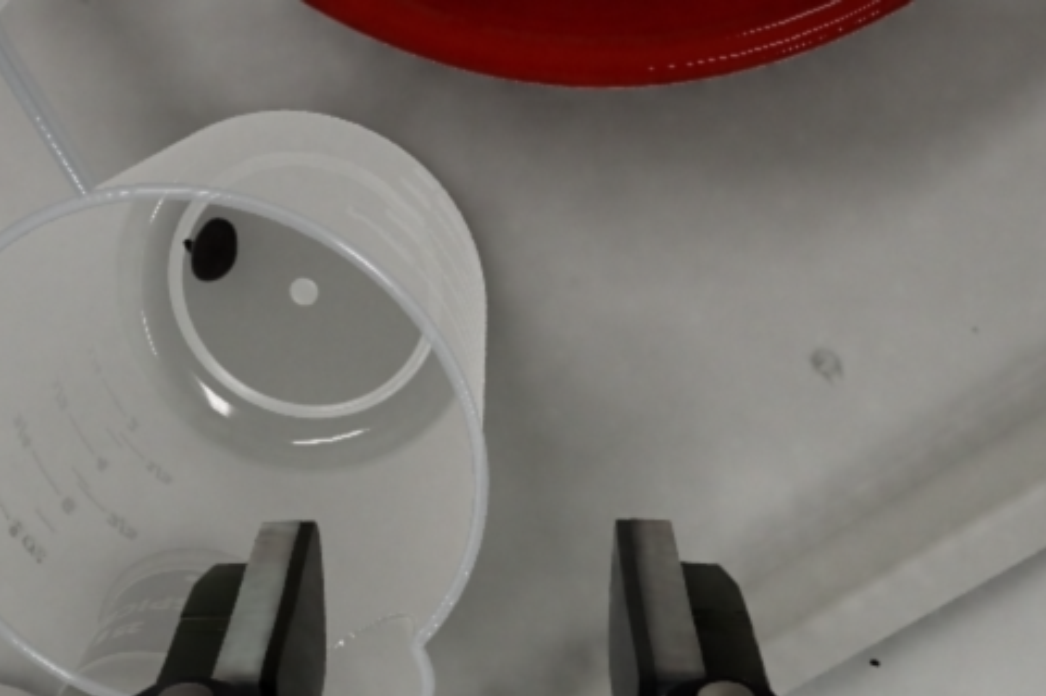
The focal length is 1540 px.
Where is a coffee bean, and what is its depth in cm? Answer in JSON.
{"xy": [209, 262], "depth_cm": 27.8}
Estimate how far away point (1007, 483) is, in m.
0.279
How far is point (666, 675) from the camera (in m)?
0.150
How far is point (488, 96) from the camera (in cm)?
26.9
